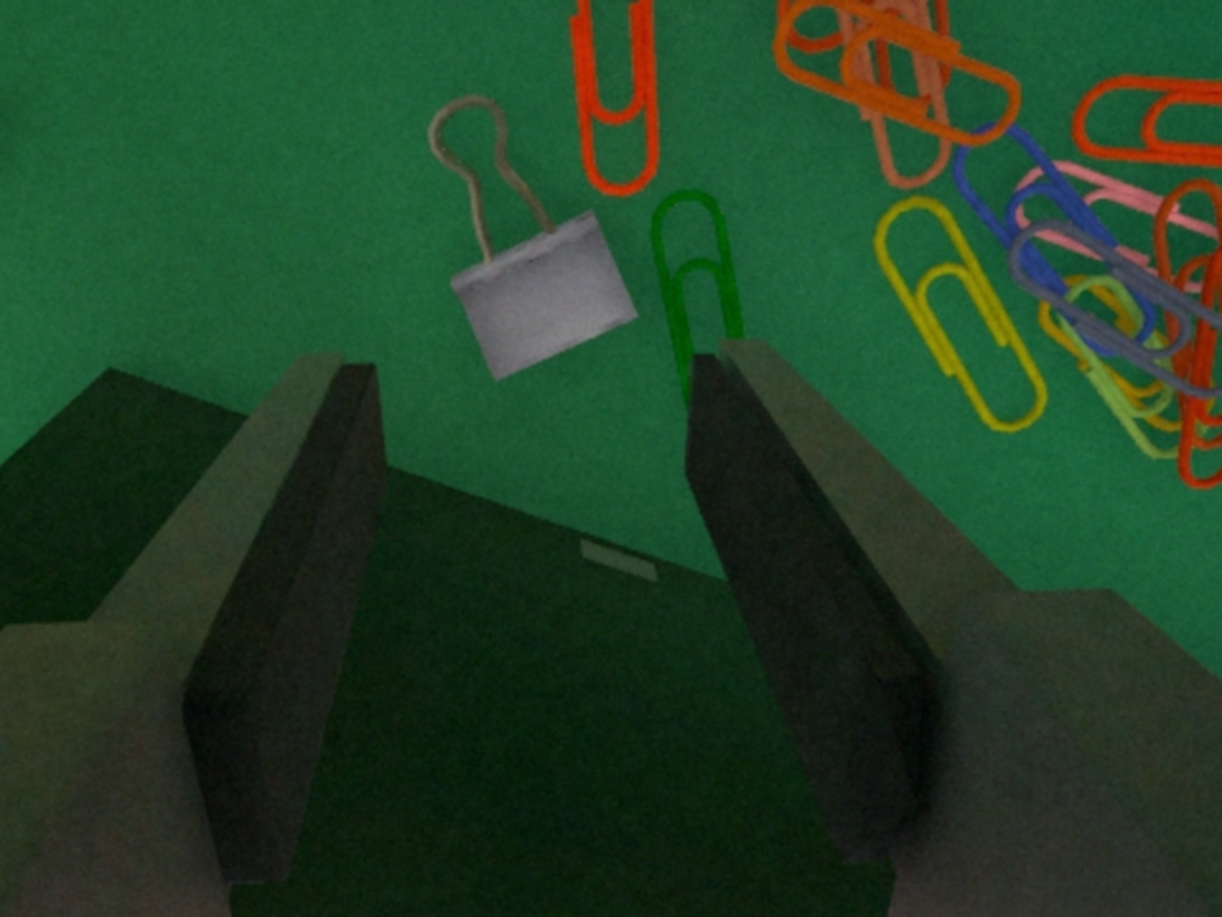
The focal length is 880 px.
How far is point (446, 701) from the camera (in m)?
0.07
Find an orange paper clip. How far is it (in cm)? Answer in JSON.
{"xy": [869, 100], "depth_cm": 8.6}
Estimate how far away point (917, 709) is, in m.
0.04
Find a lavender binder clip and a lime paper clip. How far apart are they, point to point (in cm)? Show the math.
Lavender binder clip: pixel (502, 299), depth ~ 9.4 cm
Lime paper clip: pixel (1108, 383), depth ~ 10.2 cm
Offset across the image ~ 7.0 cm
Depth offset = 10.2 - 9.4 = 0.8 cm
Total distance = sqrt(offset across the image**2 + depth offset**2) = sqrt(7.0**2 + 0.8**2) = 7.0 cm
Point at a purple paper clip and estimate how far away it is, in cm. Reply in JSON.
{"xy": [1118, 268], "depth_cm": 9.3}
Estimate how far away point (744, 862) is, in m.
0.07
